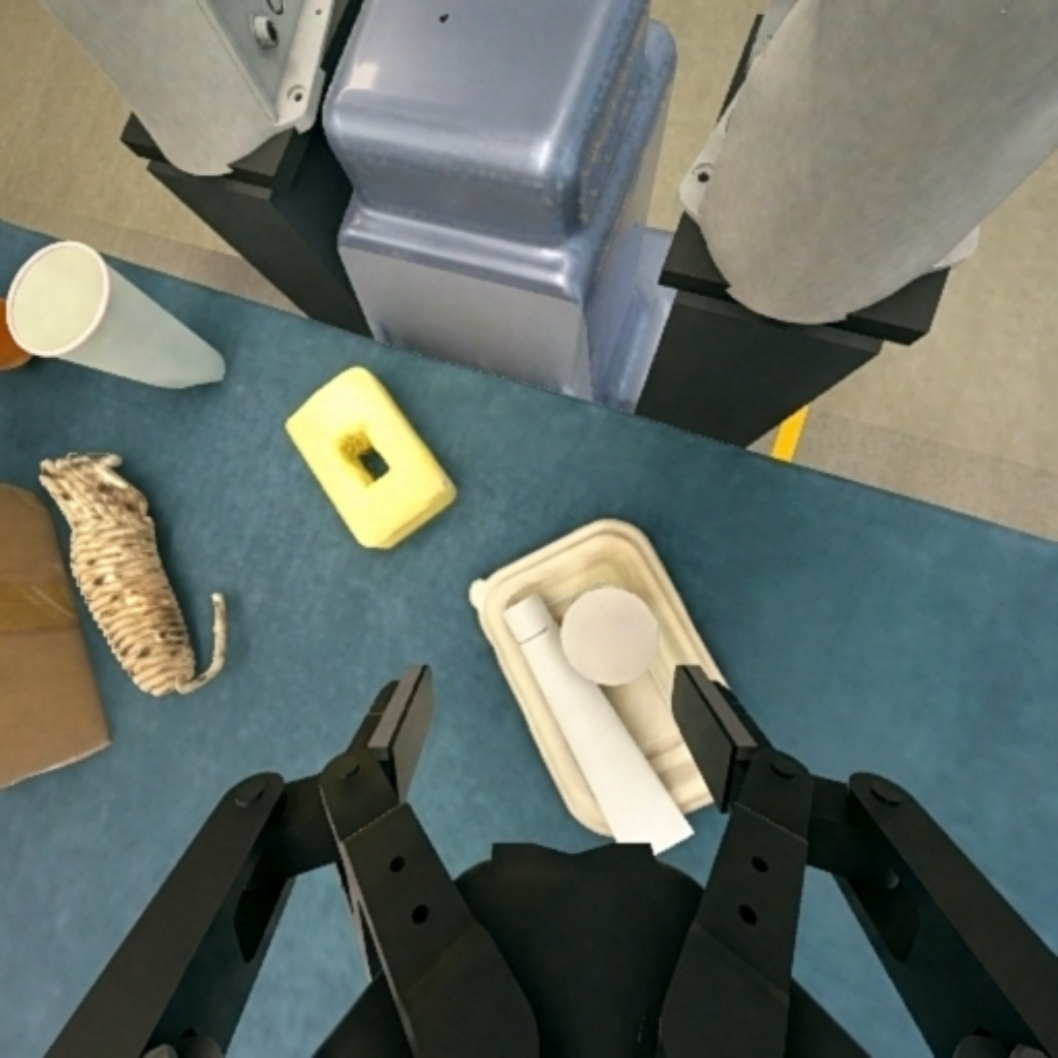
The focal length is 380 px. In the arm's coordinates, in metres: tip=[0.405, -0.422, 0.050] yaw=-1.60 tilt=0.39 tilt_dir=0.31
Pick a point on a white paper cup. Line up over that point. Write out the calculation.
White paper cup: pixel (58, 279)
Where the gripper would land: (561, 637)
Error right in the image ≈ -0.329 m
Error up in the image ≈ 0.226 m
Image right, in the arm's axes = (cos(yaw), sin(yaw)) = (cos(-1.60), sin(-1.60)) = (-0.029, -1.000)
Image up, in the arm's axes = (-sin(yaw), cos(yaw)) = (1.000, -0.029)
Move = error right × image right + error up × image up = -0.329 × (-0.029, -1.000) + 0.226 × (1.000, -0.029) = (0.236, 0.322) m
New position = tip + move = (0.405, -0.422) + (0.236, 0.322) = (0.641, -0.100) m
Length of the move = √(0.236² + 0.322²) = 0.399 m
Lined up before the move (within 0.02 m)? 0.399 ≥ 0.02, so no
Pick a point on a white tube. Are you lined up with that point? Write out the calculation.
White tube: pixel (581, 713)
Where the gripper would land: (561, 637)
Error right in the image ≈ 0.010 m
Error up in the image ≈ -0.048 m
Image right, in the arm's axes = (cos(yaw), sin(yaw)) = (cos(-1.60), sin(-1.60)) = (-0.029, -1.000)
Image up, in the arm's axes = (-sin(yaw), cos(yaw)) = (1.000, -0.029)
Move = error right × image right + error up × image up = 0.010 × (-0.029, -1.000) + (-0.048) × (1.000, -0.029) = (-0.048, -0.009) m
New position = tip + move = (0.405, -0.422) + (-0.048, -0.009) = (0.357, -0.431) m
Length of the move = √((-0.048)² + (-0.009)²) = 0.049 m
Lined up (within 0.02 m)? 0.049 ≥ 0.02, so no
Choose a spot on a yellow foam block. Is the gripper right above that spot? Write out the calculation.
Yellow foam block: pixel (350, 482)
Where the gripper would land: (561, 637)
Error right in the image ≈ -0.145 m
Error up in the image ≈ 0.096 m
Image right, in the arm's axes = (cos(yaw), sin(yaw)) = (cos(-1.60), sin(-1.60)) = (-0.029, -1.000)
Image up, in the arm's axes = (-sin(yaw), cos(yaw)) = (1.000, -0.029)
Move = error right × image right + error up × image up = -0.145 × (-0.029, -1.000) + 0.096 × (1.000, -0.029) = (0.100, 0.142) m
New position = tip + move = (0.405, -0.422) + (0.100, 0.142) = (0.505, -0.280) m
Length of the move = √(0.100² + 0.142²) = 0.174 m
Lined up (within 0.02 m)? 0.174 ≥ 0.02, so no
